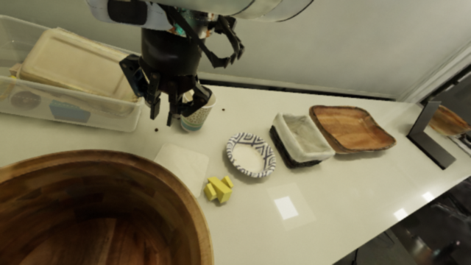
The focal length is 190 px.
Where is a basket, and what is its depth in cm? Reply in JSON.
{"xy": [302, 140], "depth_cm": 71.1}
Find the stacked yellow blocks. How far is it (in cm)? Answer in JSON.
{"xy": [209, 194], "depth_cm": 43.4}
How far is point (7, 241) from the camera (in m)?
0.253
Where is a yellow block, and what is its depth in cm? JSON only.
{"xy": [224, 194], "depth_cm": 42.4}
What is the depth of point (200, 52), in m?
0.162
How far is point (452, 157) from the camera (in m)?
1.176
